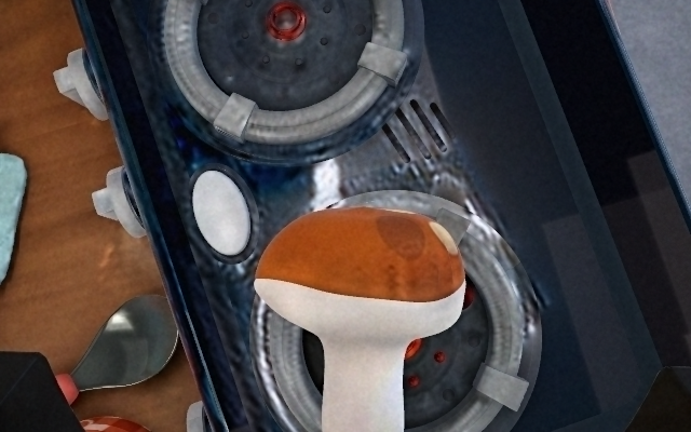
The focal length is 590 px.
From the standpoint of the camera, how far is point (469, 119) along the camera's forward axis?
19.8cm

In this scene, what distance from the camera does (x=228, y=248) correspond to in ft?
0.628

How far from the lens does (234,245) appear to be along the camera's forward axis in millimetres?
192

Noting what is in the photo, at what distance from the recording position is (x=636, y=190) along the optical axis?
0.193 meters

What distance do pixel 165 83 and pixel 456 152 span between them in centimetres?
10.0

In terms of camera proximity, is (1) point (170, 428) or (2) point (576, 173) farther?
(1) point (170, 428)

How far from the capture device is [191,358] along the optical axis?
0.193m

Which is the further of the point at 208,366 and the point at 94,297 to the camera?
the point at 94,297

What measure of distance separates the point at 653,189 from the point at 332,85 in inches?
4.37

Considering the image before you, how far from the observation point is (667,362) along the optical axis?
0.188m

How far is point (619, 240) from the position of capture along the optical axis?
19.2 cm

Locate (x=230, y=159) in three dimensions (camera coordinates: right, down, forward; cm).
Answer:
(-3.9, -1.9, 19.8)

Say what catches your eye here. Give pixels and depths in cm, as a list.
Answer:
- red-handled spoon (122,360): 24.3 cm

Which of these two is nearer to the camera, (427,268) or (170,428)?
(427,268)

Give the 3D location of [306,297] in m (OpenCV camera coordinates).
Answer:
(-0.010, 0.021, 0.149)

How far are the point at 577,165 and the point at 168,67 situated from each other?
0.140m

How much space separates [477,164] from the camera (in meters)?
0.197

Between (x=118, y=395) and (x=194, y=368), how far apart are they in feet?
0.242
